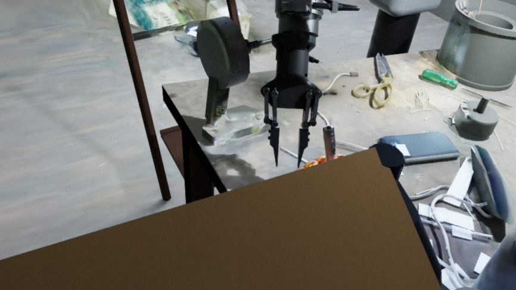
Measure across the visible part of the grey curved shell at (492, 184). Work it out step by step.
Actual size ≈ 4.9 cm
Opposite edges: (478, 192), (505, 178)
Size in the image = √((505 − 478)² + (192 − 178)²) = 30 px
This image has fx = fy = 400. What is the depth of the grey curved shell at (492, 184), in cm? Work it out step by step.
Depth = focal length × actual size / size in the image = 400 × 4.9 / 30 = 65.3 cm
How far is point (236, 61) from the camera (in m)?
0.617
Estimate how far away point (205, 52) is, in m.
0.672
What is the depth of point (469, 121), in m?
0.790
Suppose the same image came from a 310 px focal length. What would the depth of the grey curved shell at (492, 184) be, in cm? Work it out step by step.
Depth = focal length × actual size / size in the image = 310 × 4.9 / 30 = 50.6 cm
